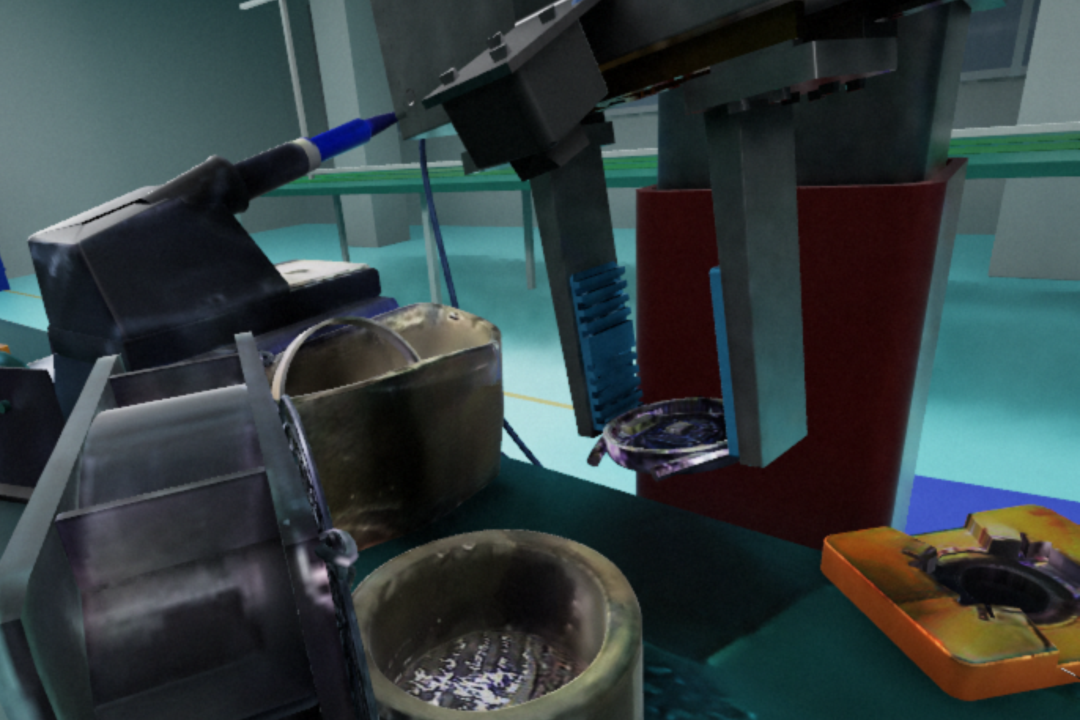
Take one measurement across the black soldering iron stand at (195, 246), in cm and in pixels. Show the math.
Real size ≈ 8.1 cm
Edge pixels: (173, 179), (227, 344)
Size in the image = √((227 - 173)² + (344 - 179)²) = 174 px
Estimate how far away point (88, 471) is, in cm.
12.1
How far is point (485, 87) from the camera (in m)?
0.13
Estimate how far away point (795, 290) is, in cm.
15.8
